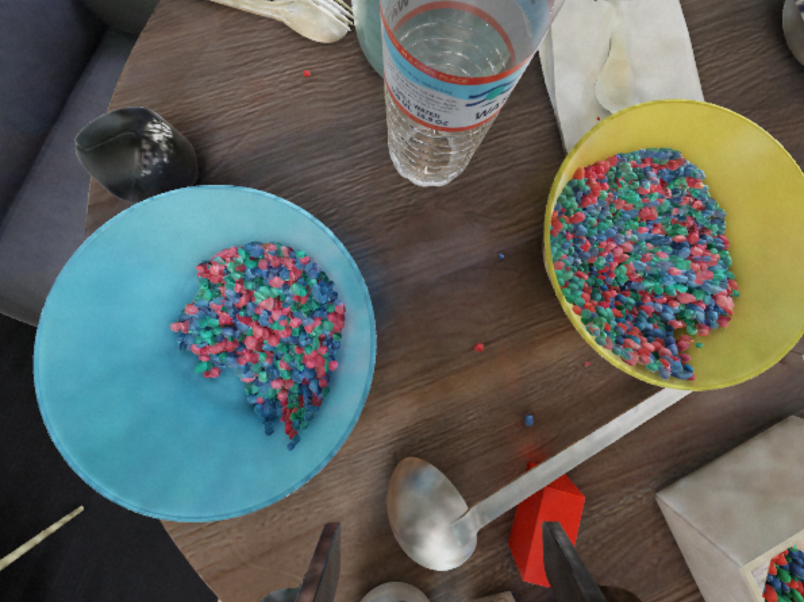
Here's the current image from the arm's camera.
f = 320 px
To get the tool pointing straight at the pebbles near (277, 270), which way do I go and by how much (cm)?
10.5 centimetres to the left; 11.9 centimetres up

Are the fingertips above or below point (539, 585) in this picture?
above

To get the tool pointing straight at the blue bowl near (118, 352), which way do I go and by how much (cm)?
19.3 centimetres to the left; 6.8 centimetres up

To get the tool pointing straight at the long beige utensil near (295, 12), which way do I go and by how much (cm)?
10.5 centimetres to the left; 32.1 centimetres up

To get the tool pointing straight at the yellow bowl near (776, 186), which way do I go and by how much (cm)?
22.2 centimetres to the right; 17.2 centimetres up

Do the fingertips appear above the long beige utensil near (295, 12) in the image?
no

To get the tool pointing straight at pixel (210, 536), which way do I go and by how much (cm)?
15.5 centimetres to the left; 6.7 centimetres down

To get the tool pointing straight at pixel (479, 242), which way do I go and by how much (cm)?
3.9 centimetres to the right; 14.2 centimetres up

